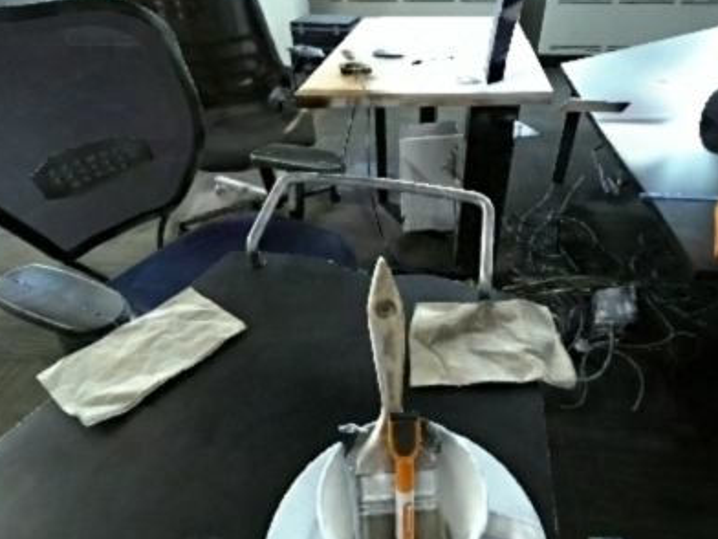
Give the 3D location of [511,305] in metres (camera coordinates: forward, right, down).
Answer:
(0.474, 0.168, 0.039)

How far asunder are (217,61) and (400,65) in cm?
83.9

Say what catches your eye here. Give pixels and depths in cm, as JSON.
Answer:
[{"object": "beige paper napkin", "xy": [528, 347], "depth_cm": 43.0}, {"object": "office chair", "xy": [70, 143], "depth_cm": 98.4}, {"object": "desk", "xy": [488, 154], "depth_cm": 134.6}, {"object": "white mug", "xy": [336, 519], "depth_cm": 27.1}]

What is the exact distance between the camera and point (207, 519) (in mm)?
337

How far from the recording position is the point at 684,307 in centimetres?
142.7

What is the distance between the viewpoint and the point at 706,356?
4.129ft

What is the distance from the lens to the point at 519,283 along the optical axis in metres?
1.584

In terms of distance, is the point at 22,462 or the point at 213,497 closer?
the point at 213,497

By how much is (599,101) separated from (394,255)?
95.8 centimetres

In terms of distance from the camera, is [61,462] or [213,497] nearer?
[213,497]

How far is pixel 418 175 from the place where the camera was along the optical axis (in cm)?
152.4

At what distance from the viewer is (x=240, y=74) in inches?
68.77

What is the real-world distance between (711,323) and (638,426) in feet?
1.781

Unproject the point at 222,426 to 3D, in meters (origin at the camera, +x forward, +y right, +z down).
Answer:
(0.399, -0.115, 0.136)

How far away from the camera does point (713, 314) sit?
1.391m

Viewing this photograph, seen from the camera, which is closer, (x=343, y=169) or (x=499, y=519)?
(x=499, y=519)

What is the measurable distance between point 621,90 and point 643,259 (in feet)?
2.059

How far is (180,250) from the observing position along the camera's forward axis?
104.8 cm
